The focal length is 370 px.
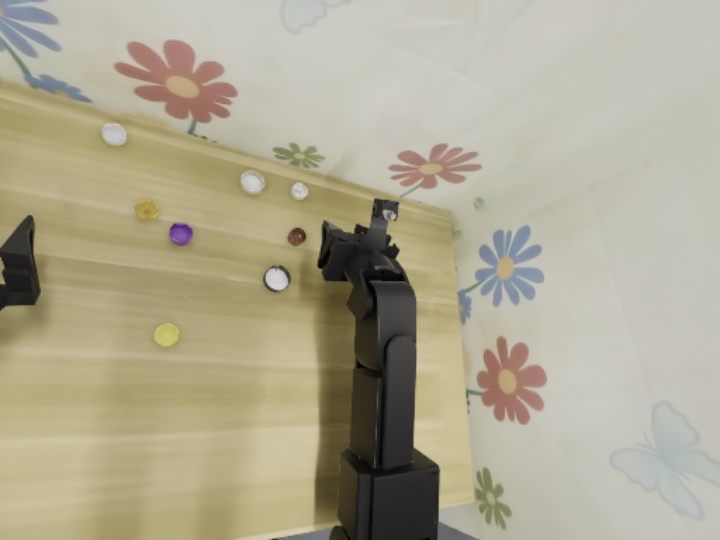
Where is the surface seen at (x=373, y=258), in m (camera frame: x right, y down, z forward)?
(0.017, -0.016, 0.479)

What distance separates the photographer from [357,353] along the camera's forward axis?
467 mm

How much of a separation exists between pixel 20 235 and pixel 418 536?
51.6 cm

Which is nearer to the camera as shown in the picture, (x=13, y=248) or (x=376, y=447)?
(x=13, y=248)

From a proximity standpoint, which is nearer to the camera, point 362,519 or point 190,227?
point 362,519

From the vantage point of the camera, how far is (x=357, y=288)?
0.454m

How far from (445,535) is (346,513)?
1.307m

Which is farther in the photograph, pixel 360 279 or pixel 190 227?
pixel 190 227

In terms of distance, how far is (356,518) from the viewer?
404mm

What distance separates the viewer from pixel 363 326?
0.455 m

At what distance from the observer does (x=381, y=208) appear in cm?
45.8

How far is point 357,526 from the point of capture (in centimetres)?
40.2

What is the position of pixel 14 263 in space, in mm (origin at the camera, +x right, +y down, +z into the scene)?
(-313, -6, 332)

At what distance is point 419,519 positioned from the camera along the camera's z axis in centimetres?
41.9

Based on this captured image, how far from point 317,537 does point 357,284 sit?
116.1 cm

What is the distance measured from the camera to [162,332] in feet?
1.662
